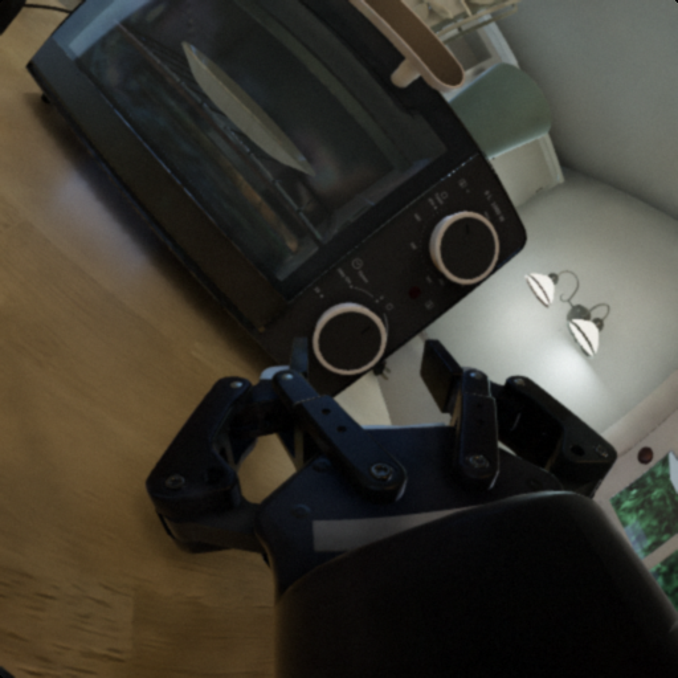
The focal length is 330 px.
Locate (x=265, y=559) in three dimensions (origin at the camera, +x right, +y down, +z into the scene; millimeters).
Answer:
(-18, 55, 68)

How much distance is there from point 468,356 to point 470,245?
4.910ft

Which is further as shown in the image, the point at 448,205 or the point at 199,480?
the point at 448,205

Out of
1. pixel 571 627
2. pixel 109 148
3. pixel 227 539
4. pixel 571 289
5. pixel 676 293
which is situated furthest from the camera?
pixel 571 289

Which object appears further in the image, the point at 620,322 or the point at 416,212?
the point at 620,322

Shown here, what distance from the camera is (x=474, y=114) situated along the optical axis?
0.751ft

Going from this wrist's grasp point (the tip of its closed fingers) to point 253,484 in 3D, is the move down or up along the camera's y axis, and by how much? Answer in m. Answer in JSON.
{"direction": "down", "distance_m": 0.069}

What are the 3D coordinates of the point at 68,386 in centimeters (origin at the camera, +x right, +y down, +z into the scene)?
(-10.7, 1.9, 9.8)

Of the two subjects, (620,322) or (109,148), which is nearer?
(109,148)

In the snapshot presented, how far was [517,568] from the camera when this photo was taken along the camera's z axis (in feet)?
0.09

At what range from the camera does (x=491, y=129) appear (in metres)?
0.23

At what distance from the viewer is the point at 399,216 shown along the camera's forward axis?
182mm

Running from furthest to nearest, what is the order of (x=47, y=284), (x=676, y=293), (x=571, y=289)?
(x=571, y=289) > (x=676, y=293) > (x=47, y=284)

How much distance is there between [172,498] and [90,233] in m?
0.17

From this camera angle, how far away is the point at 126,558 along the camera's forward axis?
7.9 cm

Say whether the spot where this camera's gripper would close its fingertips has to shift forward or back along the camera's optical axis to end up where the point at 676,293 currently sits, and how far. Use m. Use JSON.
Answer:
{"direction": "forward", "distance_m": 0.735}

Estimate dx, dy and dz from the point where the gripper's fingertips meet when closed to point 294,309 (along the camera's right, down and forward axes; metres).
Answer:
(-0.041, -0.025, 0.025)

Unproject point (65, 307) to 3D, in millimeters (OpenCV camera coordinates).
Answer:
(-124, -14, 113)

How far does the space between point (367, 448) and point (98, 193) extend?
229 millimetres

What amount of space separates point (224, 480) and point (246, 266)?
0.449 ft

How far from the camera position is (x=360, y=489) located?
69 millimetres

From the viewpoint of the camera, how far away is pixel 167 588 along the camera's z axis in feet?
0.27

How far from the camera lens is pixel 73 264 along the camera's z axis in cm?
12.7

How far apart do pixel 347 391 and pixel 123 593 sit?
0.28 meters

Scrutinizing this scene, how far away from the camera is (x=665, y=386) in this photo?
0.80 metres

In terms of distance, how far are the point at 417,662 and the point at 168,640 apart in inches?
4.19

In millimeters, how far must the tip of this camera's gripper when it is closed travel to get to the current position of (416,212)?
89
